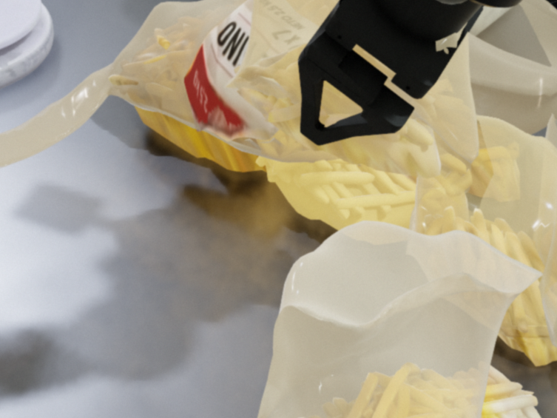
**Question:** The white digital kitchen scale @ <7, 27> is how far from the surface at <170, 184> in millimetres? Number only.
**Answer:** 218

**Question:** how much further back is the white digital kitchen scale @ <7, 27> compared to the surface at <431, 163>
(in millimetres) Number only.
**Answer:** 341

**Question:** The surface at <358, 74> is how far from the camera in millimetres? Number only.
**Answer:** 779

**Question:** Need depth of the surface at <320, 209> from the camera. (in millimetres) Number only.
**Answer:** 1020

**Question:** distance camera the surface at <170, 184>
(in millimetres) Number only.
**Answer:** 1074

